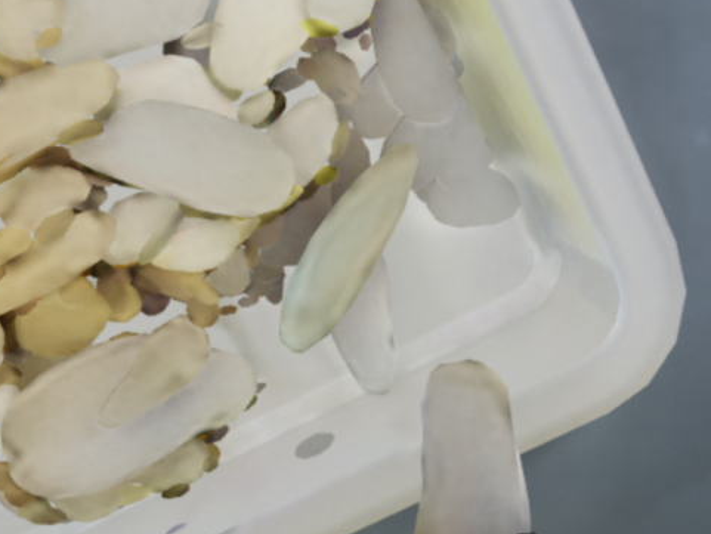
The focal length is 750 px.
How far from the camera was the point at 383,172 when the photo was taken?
0.482ft

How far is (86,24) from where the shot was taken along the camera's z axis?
0.148 m

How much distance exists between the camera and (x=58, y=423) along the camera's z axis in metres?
0.162

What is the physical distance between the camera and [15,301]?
14.9 cm

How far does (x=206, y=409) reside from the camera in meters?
0.170

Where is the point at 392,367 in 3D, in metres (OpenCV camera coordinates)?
(0.009, 0.023, 0.167)

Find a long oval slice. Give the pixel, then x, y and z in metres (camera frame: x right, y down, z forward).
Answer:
(476, 475), at (0.019, 0.031, 0.110)

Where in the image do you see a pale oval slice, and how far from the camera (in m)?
[147,151], 0.142 m

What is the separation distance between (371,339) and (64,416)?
6.3cm

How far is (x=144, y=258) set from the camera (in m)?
0.145

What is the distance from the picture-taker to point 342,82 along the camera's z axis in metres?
0.156

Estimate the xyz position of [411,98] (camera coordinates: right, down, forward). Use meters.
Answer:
(0.012, -0.034, 0.154)

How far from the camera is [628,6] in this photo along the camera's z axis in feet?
0.506
